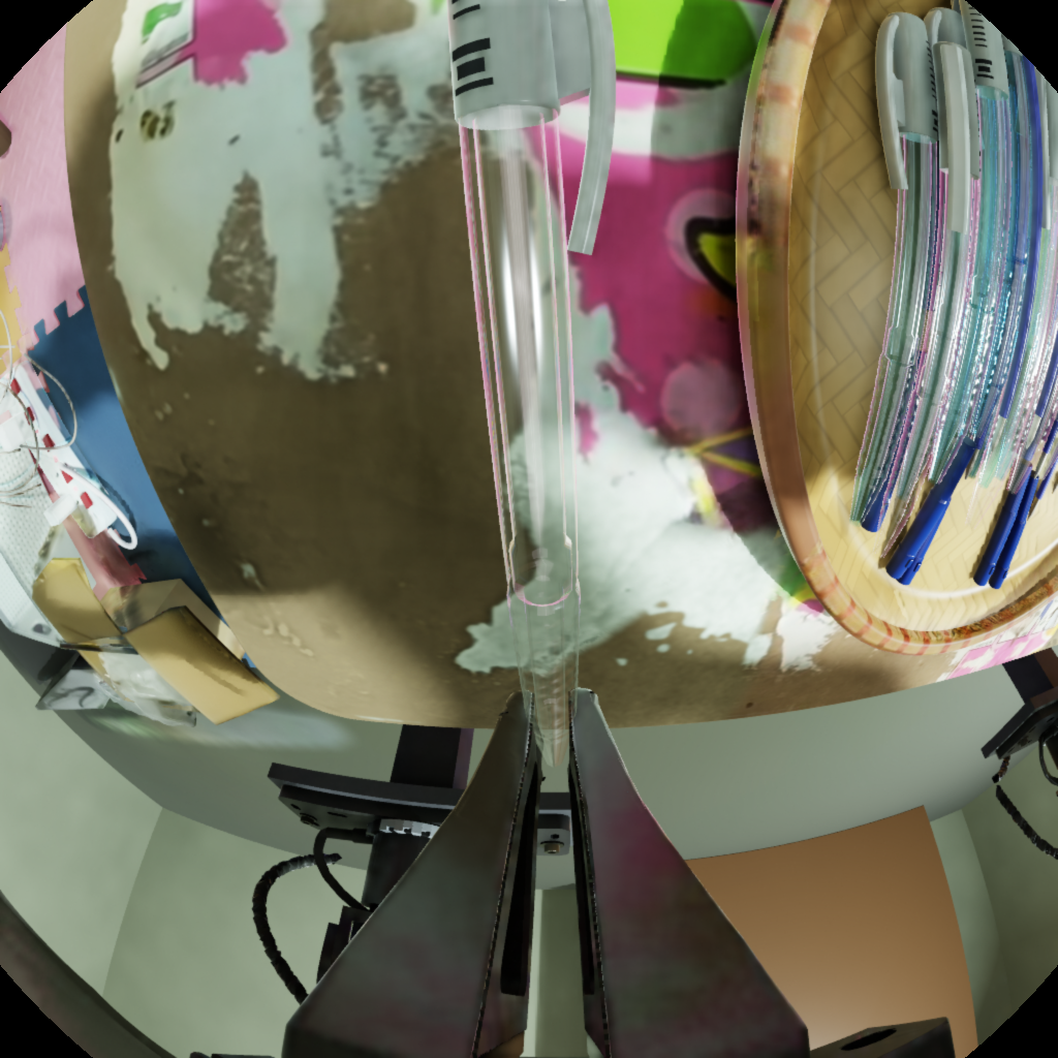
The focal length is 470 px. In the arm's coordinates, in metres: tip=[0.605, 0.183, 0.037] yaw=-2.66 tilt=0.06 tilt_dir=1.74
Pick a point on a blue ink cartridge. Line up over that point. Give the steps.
Blue ink cartridge: at (1024, 329)
Going straight down, the gripper lands at: (553, 549)
Error right in the picture ≈ 0.124 m
Error up in the picture ≈ 0.081 m
Picture right, in the arm's axes = (cos(yaw), sin(yaw)) = (cos(-2.66), sin(-2.66)) = (-0.886, -0.463)
Picture up, in the arm's axes = (-sin(yaw), cos(yaw)) = (0.463, -0.886)
Move = error right · picture right + error up · picture up = 0.124 · (-0.886, -0.463) + 0.081 · (0.463, -0.886) = (-0.072, -0.129) m
New position = tip + move = (0.605, 0.183) + (-0.072, -0.129) = (0.533, 0.054) m
Length of the move = √((-0.072)² + (-0.129)²) = 0.148 m
Lined up to begin with (within 0.02 m)? 0.148 ≥ 0.02, so no
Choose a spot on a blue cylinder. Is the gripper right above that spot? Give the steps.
Blue cylinder: at (1004, 516)
Going straight down, the gripper lands at: (553, 549)
Error right in the picture ≈ 0.172 m
Error up in the picture ≈ 0.012 m
Picture right, in the arm's axes = (cos(yaw), sin(yaw)) = (cos(-2.66), sin(-2.66)) = (-0.886, -0.463)
Picture up, in the arm's axes = (-sin(yaw), cos(yaw)) = (0.463, -0.886)
Move = error right · picture right + error up · picture up = 0.172 · (-0.886, -0.463) + 0.012 · (0.463, -0.886) = (-0.147, -0.090) m
New position = tip + move = (0.605, 0.183) + (-0.147, -0.090) = (0.458, 0.093) m
Length of the move = √((-0.147)² + (-0.090)²) = 0.172 m
Lined up (within 0.02 m)? 0.172 ≥ 0.02, so no
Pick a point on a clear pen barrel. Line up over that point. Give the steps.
Clear pen barrel: at (928, 407)
Going straight down, the gripper lands at: (553, 549)
Error right in the picture ≈ 0.095 m
Error up in the picture ≈ 0.054 m
Picture right, in the arm's axes = (cos(yaw), sin(yaw)) = (cos(-2.66), sin(-2.66)) = (-0.886, -0.463)
Picture up, in the arm's axes = (-sin(yaw), cos(yaw)) = (0.463, -0.886)
Move = error right · picture right + error up · picture up = 0.095 · (-0.886, -0.463) + 0.054 · (0.463, -0.886) = (-0.059, -0.092) m
New position = tip + move = (0.605, 0.183) + (-0.059, -0.092) = (0.546, 0.091) m
Length of the move = √((-0.059)² + (-0.092)²) = 0.109 m
Lined up to begin with (within 0.02 m)? 0.109 ≥ 0.02, so no
